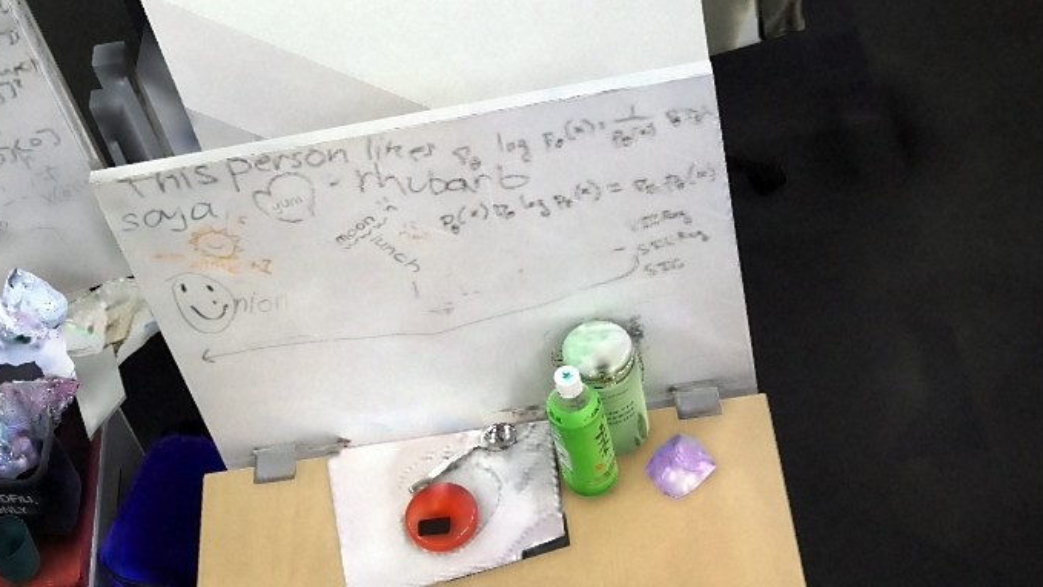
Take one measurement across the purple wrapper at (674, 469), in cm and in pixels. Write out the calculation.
Physical span ≈ 7.8 cm
Edges: (656, 485), (703, 446)
Span in pixels = √((703 - 656)² + (485 - 446)²) = 61 px
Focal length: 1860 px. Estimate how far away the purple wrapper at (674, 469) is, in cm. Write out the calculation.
Distance = focal length × physical span / span in pixels = 1860 × 7.8 / 61 = 237.8 cm
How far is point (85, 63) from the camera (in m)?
3.391
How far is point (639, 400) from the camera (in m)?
2.274
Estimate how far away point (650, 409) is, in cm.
235.5
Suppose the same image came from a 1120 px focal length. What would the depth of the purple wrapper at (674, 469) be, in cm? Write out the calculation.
Distance = focal length × physical span / span in pixels = 1120 × 7.8 / 61 = 143.2 cm
